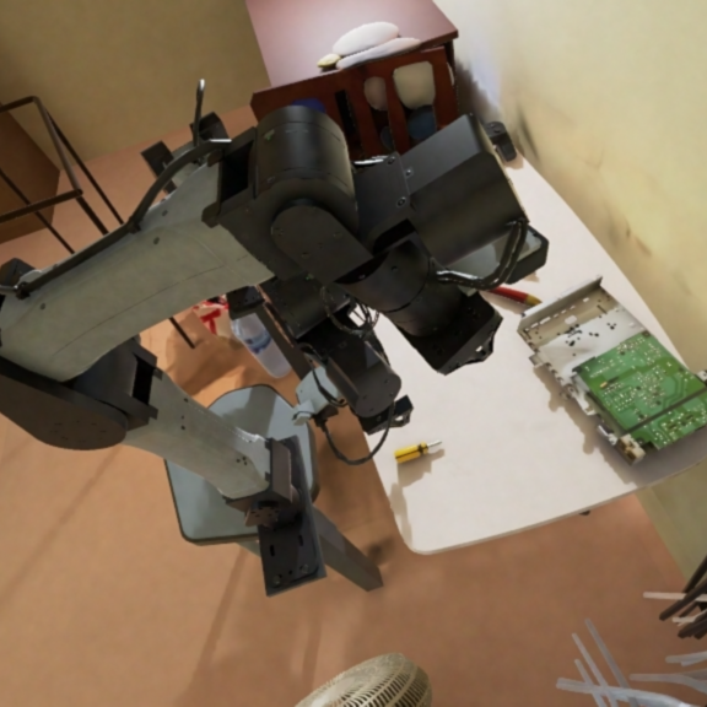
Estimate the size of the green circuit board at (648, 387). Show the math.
True span: about 14.4 cm
Opposite edges: (612, 348), (689, 432)
Apparent span = sqrt((689 - 612)^2 + (432 - 348)^2) = 114 px
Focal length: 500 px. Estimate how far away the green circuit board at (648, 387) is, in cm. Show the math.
Distance from the camera = focal length * true span / apparent span = 500 * 14.4 / 114 = 63.2 cm
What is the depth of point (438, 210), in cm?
28.8
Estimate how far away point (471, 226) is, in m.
0.290
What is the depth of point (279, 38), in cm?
124.4
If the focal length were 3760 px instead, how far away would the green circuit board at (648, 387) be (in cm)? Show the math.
Distance from the camera = focal length * true span / apparent span = 3760 * 14.4 / 114 = 474.9 cm
